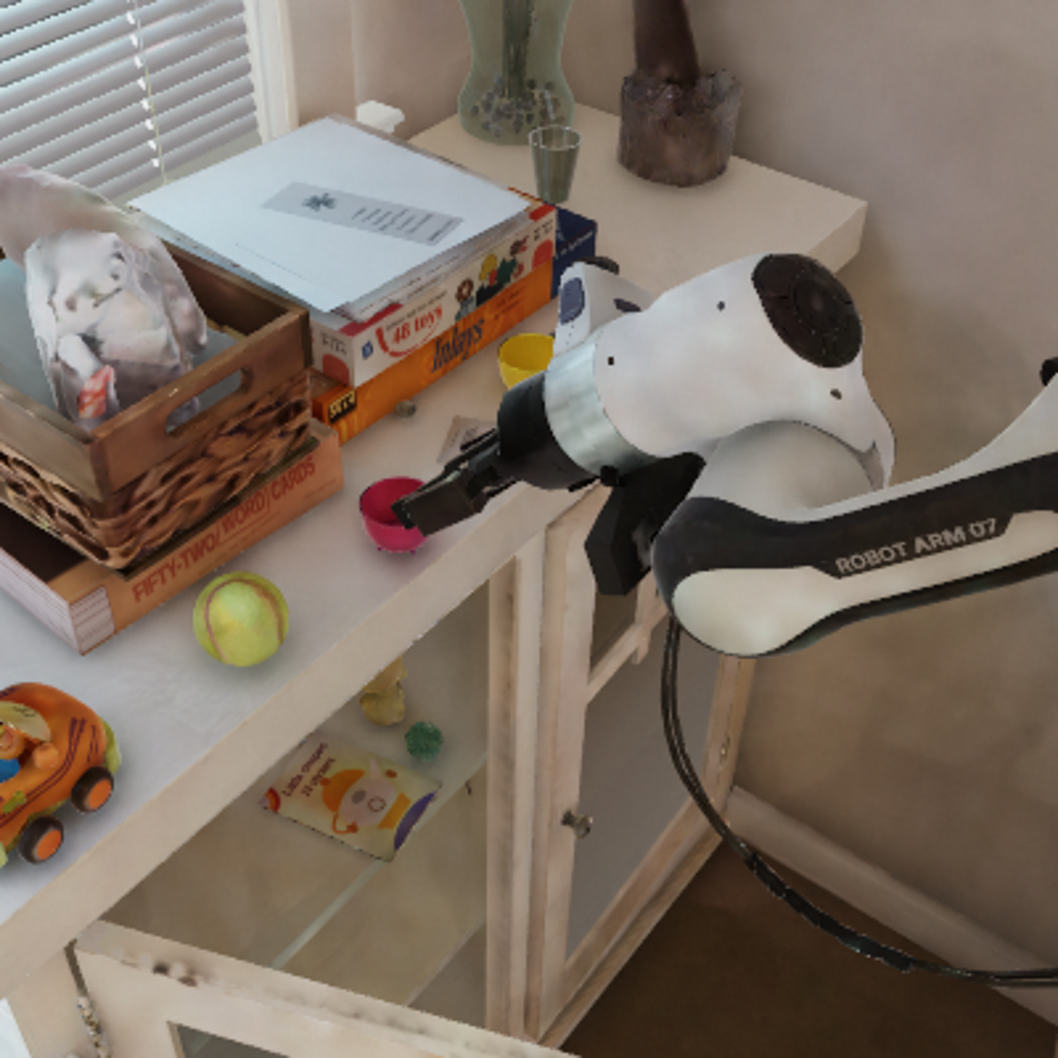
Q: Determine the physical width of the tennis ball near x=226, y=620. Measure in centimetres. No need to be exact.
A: Side to side, the width of the tennis ball near x=226, y=620 is about 6 cm.
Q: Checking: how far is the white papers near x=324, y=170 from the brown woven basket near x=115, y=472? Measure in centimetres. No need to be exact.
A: A string stretched from the white papers near x=324, y=170 to the brown woven basket near x=115, y=472 would measure 48 cm.
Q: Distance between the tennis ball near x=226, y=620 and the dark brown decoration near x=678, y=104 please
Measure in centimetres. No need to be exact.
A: The real-world distance between the tennis ball near x=226, y=620 and the dark brown decoration near x=678, y=104 is approximately 79 cm.
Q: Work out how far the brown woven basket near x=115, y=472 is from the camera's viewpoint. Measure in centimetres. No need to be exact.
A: The distance between the lens and the brown woven basket near x=115, y=472 is 86 cm.
